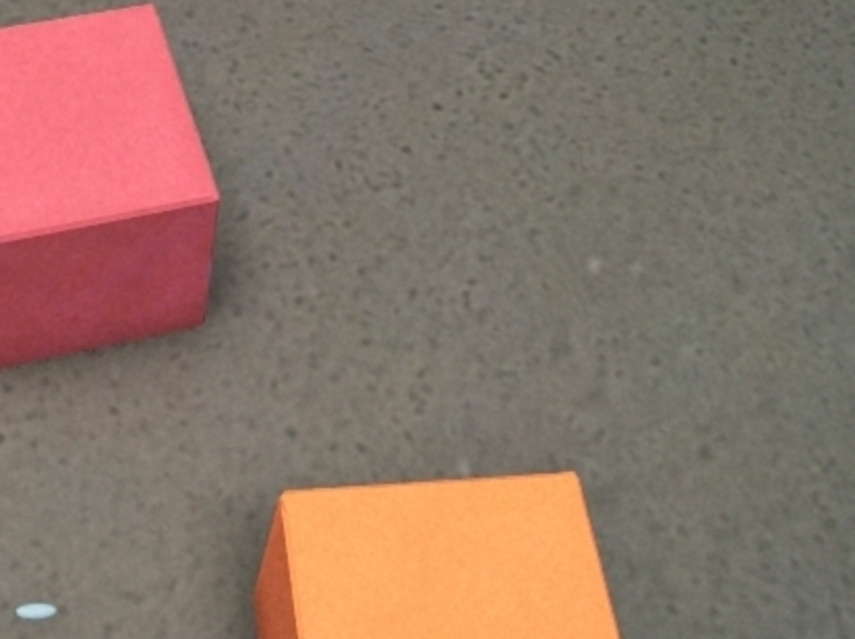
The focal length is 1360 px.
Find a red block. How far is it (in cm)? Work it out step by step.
Pixel: (65, 137)
Opposite edges: (45, 20), (113, 345)
Span in pixels = √((113 - 45)² + (345 - 20)²) = 332 px
Physical span ≈ 7.8 cm
Distance from the camera = focal length · physical span / span in pixels = 1360 · 7.8 / 332 = 32.0 cm
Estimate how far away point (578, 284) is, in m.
0.349
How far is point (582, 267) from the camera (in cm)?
35.2
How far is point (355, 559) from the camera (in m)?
0.244
